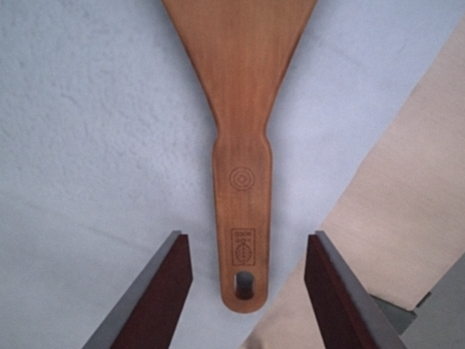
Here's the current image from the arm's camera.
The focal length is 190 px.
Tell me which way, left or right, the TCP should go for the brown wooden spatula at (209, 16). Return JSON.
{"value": "left"}
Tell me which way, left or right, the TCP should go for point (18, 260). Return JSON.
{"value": "left"}
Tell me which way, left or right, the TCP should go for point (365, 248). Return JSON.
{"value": "right"}
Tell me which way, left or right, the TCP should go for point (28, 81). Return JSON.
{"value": "left"}
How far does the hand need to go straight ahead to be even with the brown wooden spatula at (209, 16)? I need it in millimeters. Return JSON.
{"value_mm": 9}
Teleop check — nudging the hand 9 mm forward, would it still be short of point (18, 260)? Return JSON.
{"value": true}
